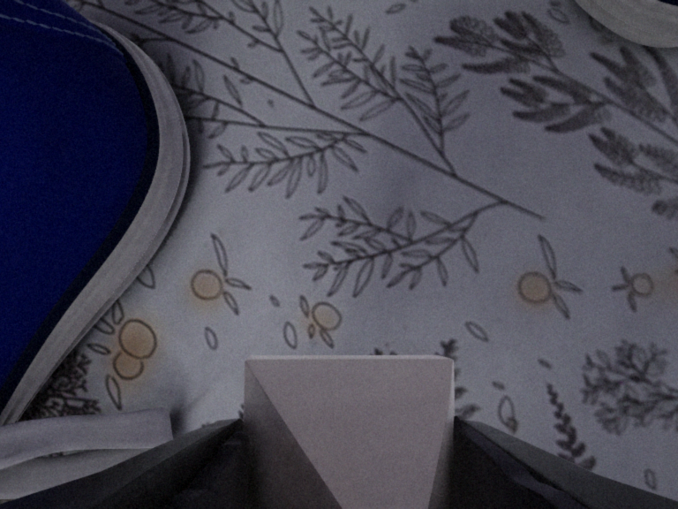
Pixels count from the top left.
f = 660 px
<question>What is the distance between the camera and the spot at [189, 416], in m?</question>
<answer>Approximately 0.182 m</answer>
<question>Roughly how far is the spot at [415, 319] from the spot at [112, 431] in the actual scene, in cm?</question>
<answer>Approximately 8.0 cm</answer>
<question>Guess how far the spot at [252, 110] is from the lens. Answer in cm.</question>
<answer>Approximately 18.4 cm</answer>
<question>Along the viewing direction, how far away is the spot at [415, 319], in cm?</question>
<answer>Approximately 17.8 cm</answer>
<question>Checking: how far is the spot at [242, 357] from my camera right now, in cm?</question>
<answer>Approximately 18.1 cm</answer>
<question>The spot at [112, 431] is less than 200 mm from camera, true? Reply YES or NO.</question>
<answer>YES</answer>
